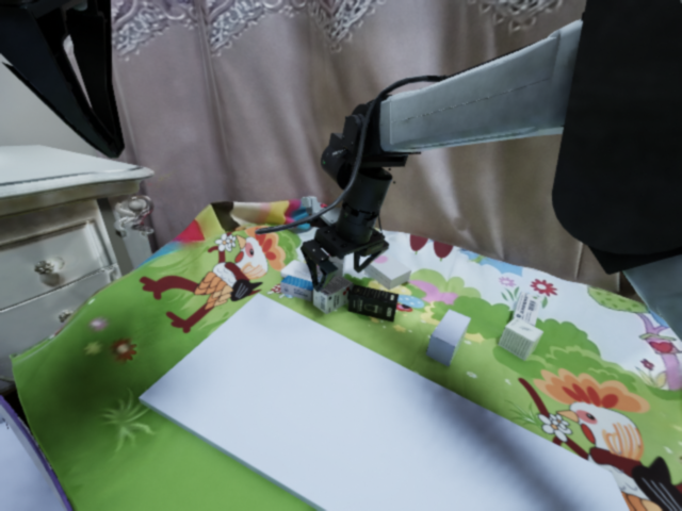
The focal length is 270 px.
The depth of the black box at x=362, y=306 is 0.478 metres.
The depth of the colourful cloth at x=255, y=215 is 0.620 metres.
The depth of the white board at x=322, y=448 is 0.274 metres.
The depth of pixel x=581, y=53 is 0.133 metres.
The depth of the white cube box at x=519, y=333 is 0.406 metres.
